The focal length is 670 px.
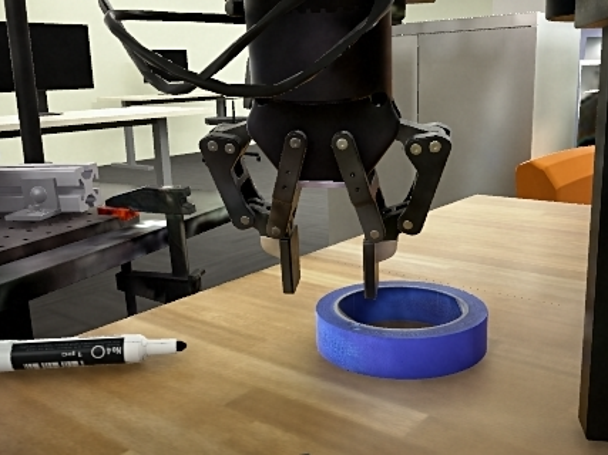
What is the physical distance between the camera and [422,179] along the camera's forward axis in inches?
14.08

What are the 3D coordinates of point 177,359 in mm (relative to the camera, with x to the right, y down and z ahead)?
(-77, 80, 406)

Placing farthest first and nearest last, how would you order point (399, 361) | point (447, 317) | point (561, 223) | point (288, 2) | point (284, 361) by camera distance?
point (561, 223) → point (447, 317) → point (284, 361) → point (399, 361) → point (288, 2)

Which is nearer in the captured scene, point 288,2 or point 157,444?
point 288,2

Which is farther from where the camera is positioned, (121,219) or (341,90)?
(121,219)

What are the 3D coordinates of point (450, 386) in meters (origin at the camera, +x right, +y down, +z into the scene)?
(0.079, 0.086, 0.359)

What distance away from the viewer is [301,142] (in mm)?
358

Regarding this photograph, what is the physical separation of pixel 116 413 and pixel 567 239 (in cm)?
47.9

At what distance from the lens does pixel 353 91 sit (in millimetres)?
328

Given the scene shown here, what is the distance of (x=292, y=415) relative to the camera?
0.334 metres

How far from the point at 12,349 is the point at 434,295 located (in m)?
0.262

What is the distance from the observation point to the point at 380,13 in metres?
0.310

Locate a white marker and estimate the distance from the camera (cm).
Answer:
(34, 360), 38.8 cm

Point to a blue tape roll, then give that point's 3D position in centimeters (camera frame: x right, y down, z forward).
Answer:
(469, 326), at (9.3, 5.6, 37.5)

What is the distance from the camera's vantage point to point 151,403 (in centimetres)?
35.2

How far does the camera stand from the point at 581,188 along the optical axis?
7.139ft

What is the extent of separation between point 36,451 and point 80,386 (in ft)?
0.218

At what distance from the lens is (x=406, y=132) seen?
0.358 metres

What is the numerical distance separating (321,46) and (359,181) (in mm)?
79
